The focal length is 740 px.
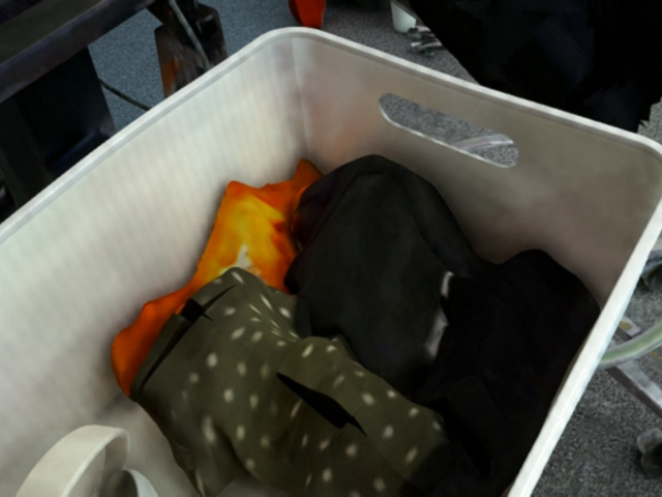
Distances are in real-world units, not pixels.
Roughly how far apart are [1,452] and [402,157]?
12.75 inches

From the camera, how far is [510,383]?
0.437m

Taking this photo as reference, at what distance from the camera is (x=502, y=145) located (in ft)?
4.273

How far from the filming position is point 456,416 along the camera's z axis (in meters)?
0.410

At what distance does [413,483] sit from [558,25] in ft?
0.994

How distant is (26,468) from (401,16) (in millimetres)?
1771

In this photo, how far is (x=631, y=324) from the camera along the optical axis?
40.32 inches

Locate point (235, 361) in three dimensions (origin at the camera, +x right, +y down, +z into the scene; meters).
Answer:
(-0.053, 0.063, 0.412)

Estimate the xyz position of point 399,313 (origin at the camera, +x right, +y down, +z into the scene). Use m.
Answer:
(0.045, 0.042, 0.475)

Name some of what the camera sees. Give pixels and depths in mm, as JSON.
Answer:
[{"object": "polka dot olive cloth", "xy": [260, 364], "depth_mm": 413}, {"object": "gray office chair", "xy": [621, 368], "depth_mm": 1116}, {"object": "hand controller", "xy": [130, 483], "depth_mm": 426}]

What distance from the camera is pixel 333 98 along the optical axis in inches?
21.24

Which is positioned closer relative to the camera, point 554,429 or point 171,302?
point 554,429

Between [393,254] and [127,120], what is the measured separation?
1.513 m

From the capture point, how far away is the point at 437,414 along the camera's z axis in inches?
16.25

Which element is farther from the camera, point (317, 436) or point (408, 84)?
point (408, 84)

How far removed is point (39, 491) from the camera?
1.236 ft

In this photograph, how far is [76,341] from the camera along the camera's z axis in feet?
1.505

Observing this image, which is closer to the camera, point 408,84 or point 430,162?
point 408,84
